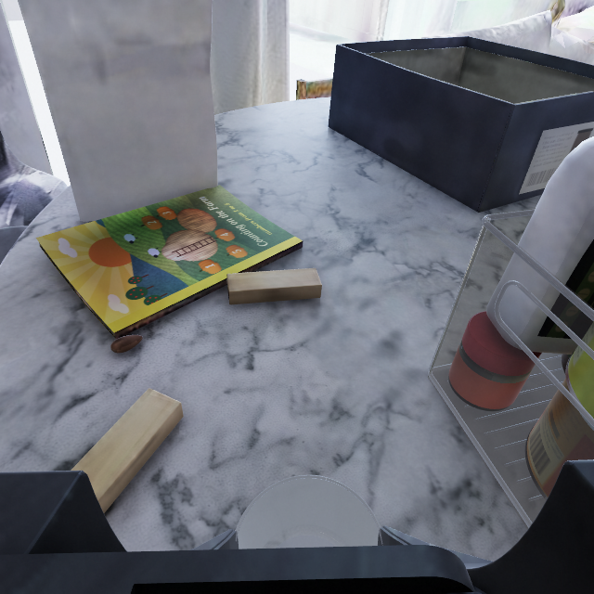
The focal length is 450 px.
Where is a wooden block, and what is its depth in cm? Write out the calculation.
Pixel: (252, 290)
Edge pixels: (227, 289), (320, 283)
Span in pixels = sqrt((320 - 227)**2 + (289 - 283)**2) = 93 px
True span ~ 7.6 cm
Depth = focal length * true span / span in pixels = 450 * 7.6 / 93 = 36.8 cm
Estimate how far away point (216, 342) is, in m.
0.33
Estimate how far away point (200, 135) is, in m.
0.44
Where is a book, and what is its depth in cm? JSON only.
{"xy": [115, 263], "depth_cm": 37.7}
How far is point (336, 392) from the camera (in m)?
0.30
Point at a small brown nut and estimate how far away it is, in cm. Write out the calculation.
Pixel: (122, 344)
Edge pixels: (110, 348), (142, 338)
Span in pixels = sqrt((142 - 110)**2 + (348 - 338)**2) = 34 px
True span ~ 2.3 cm
Depth = focal length * true span / span in pixels = 450 * 2.3 / 34 = 30.4 cm
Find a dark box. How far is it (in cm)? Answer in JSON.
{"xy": [469, 128], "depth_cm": 48.5}
